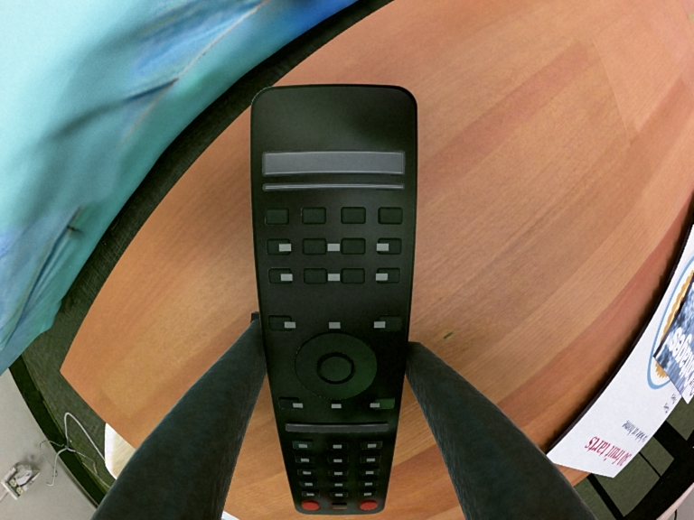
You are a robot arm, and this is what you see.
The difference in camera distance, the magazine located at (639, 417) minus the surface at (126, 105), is -105 millimeters.
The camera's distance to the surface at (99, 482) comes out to 918 millimeters.
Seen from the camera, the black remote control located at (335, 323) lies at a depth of 80 millimeters.
